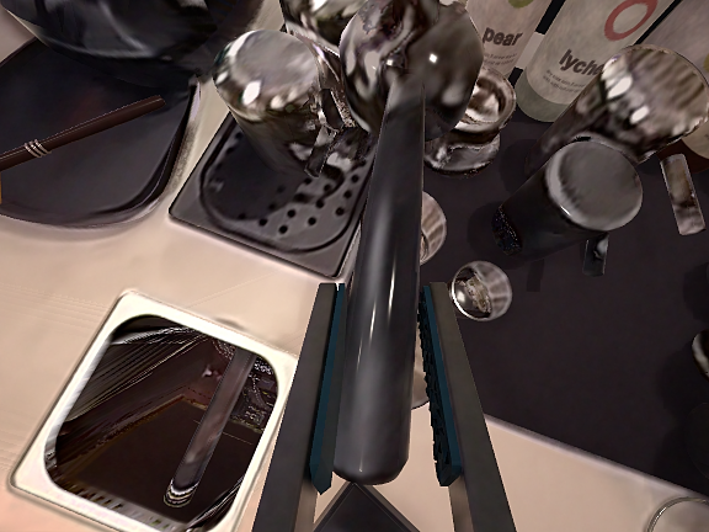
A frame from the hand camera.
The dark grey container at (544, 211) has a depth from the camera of 183mm.
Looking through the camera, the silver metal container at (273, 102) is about 201mm away.
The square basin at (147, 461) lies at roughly 284mm from the camera.
